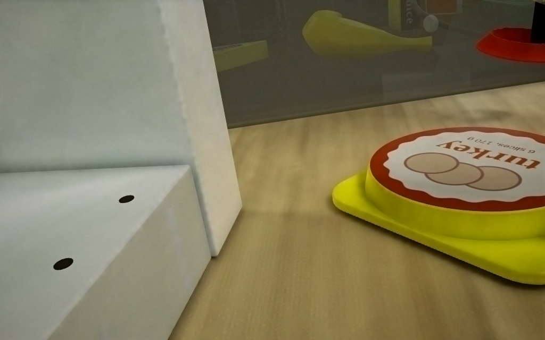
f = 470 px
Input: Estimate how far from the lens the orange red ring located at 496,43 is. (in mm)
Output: 234
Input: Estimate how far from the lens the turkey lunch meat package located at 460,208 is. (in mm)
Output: 153
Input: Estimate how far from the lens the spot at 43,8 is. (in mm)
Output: 145
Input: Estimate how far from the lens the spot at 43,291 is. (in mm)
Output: 103
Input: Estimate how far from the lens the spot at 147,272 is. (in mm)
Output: 128
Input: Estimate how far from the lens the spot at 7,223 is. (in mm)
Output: 137
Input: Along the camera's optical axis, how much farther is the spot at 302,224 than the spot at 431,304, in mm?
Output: 50
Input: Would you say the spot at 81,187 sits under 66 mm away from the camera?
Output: no
